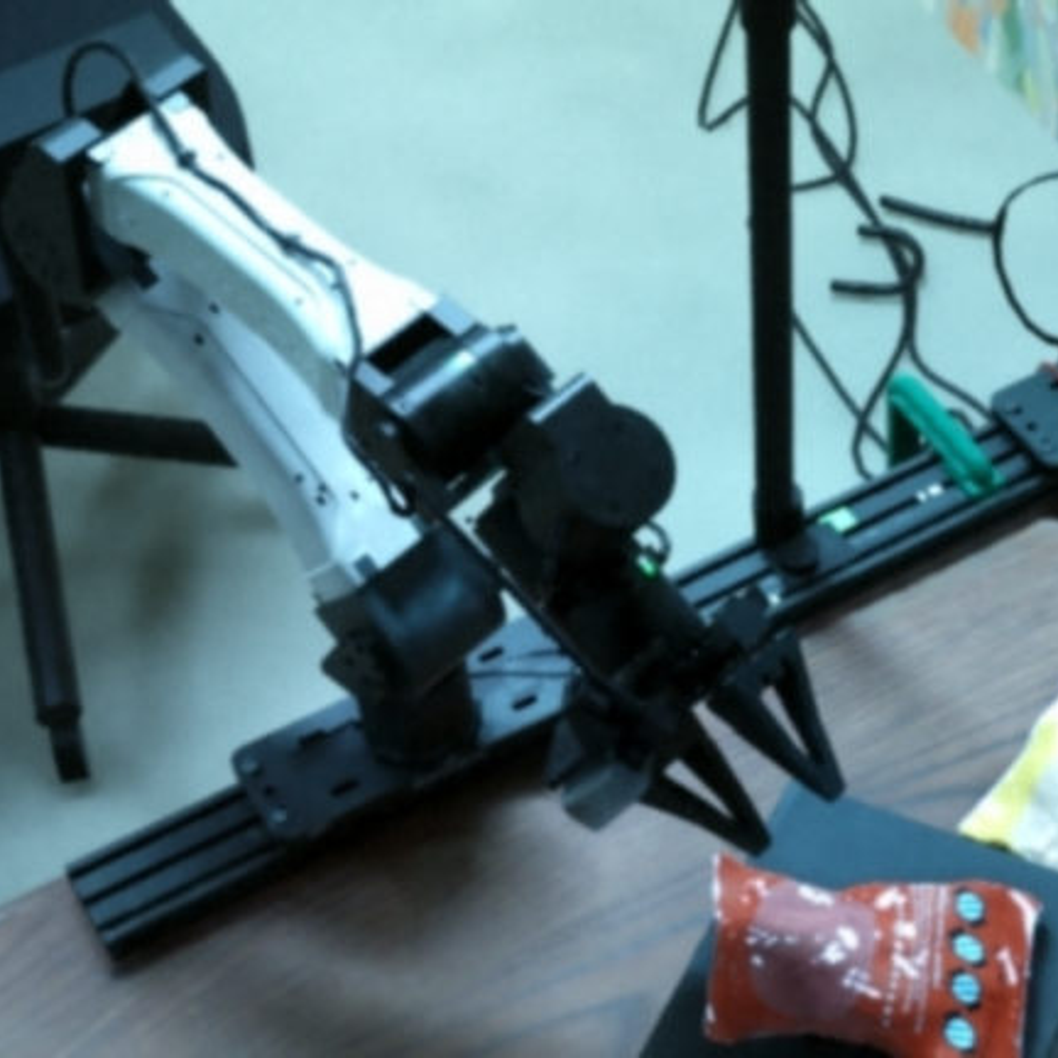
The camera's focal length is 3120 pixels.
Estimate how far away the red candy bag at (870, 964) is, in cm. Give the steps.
Real size: about 15.3 cm
Endpoints: (715, 945), (1025, 983)
Size in pixels = sqrt((1025 - 715)^2 + (983 - 945)^2) = 312 px
Distance from the camera = focal length * real size / size in pixels = 3120 * 15.3 / 312 = 153.0 cm
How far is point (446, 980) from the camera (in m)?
1.648
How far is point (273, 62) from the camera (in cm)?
326.0
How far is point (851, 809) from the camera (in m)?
1.614
